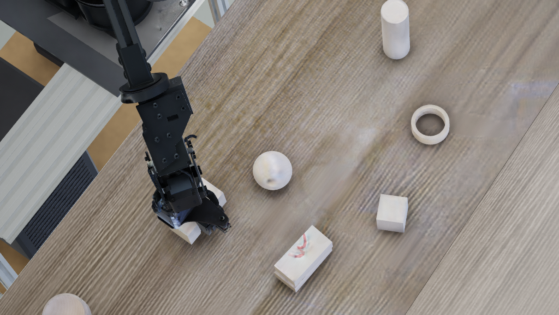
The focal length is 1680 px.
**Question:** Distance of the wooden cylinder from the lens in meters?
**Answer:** 1.83

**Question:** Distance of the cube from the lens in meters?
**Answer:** 1.78

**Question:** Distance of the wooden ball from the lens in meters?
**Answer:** 1.80

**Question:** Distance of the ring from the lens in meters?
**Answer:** 1.83

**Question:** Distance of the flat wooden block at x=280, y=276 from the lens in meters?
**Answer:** 1.78

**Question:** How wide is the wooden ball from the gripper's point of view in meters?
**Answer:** 0.04

